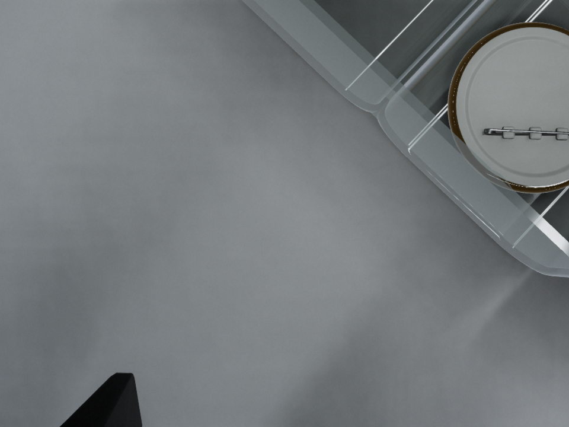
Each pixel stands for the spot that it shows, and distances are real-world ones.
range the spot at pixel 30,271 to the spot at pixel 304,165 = 0.08 metres.
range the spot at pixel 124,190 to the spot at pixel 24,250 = 0.03 metres.
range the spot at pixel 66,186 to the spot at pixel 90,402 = 0.11 metres.
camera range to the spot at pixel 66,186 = 0.22 metres.
